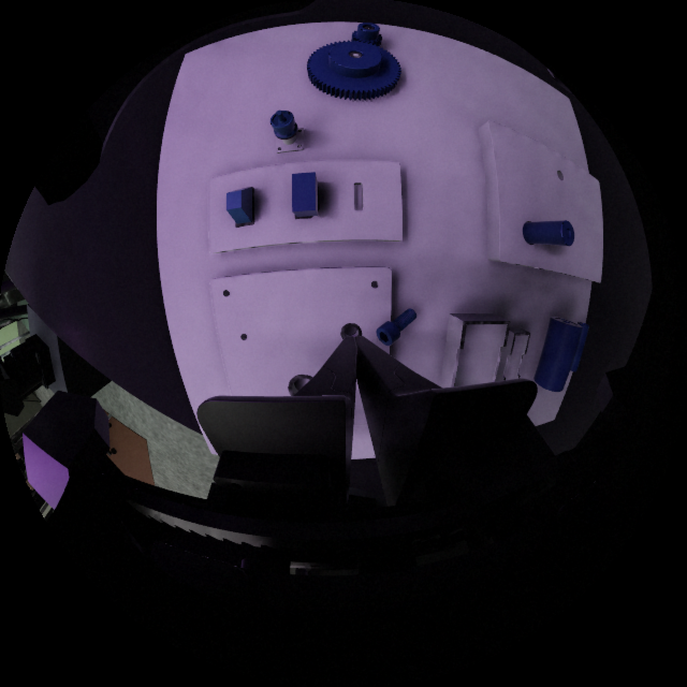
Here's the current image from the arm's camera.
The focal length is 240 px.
closer one? the large blue cylinder at (547, 370) / point (332, 492)
A. point (332, 492)
B. the large blue cylinder at (547, 370)
Answer: A. point (332, 492)
Please give distance of the small blue fastener at (386, 333) from the blue round stepped knob at (284, 128).
A. 5.0 inches
B. 10.1 inches
Answer: A. 5.0 inches
How far off is the blue round stepped knob at (284, 128) from whoever took this picture?
A. 1.3 inches
B. 2.1 inches
C. 3.3 inches
D. 5.3 inches
Answer: C. 3.3 inches
does the small blue fastener at (386, 333) sit closer to the lens than point (158, 459) does
A. Yes
B. No
Answer: A. Yes
Calculate the distance from the blue angular peg at (244, 195) to point (158, 459).
A. 43.5 inches
B. 24.3 inches
C. 77.8 inches
Answer: C. 77.8 inches
